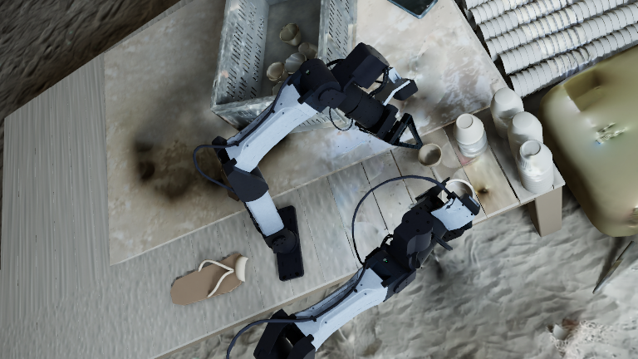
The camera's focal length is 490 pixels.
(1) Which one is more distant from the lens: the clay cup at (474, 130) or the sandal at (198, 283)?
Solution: Looking at the clay cup at (474, 130) and the sandal at (198, 283), the one further back is the sandal.
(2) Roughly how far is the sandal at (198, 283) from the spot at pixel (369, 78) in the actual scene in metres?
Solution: The distance of the sandal at (198, 283) from the spot at pixel (369, 78) is about 0.83 m.
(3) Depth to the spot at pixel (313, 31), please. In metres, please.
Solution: Along the camera's viewing axis, the spot at pixel (313, 31) is 1.52 m out.
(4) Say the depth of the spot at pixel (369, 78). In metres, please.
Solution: The depth of the spot at pixel (369, 78) is 0.89 m.
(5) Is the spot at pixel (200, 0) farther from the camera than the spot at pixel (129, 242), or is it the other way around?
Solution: Of the pair the spot at pixel (200, 0) and the spot at pixel (129, 242), the one farther out is the spot at pixel (200, 0).
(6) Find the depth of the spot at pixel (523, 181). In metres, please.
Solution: The distance between the lens and the spot at pixel (523, 181) is 1.07 m.
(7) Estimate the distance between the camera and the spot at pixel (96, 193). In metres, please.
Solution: The spot at pixel (96, 193) is at a depth of 1.73 m.
